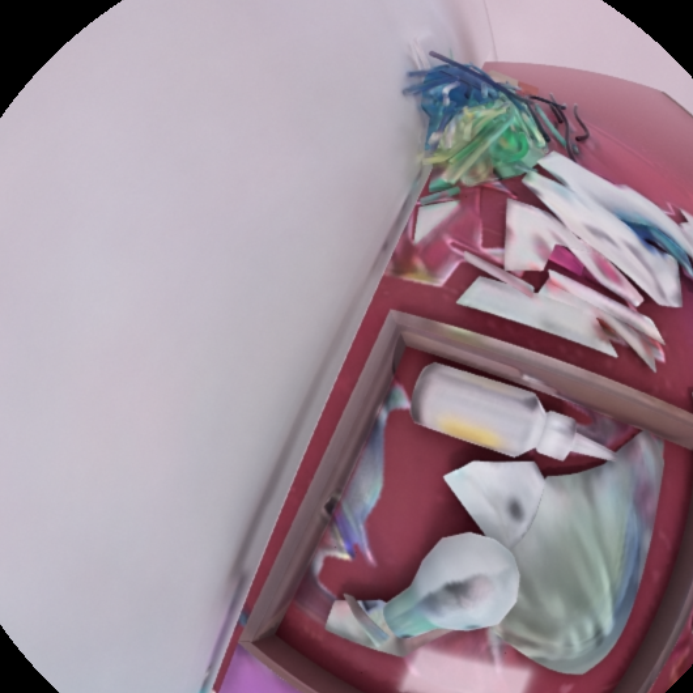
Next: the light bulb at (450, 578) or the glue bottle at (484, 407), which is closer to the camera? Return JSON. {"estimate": "light bulb"}
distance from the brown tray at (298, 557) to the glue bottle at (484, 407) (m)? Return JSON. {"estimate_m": 0.125}
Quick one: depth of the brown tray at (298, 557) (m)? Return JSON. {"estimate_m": 0.135}
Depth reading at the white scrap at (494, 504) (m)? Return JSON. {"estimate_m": 0.119}
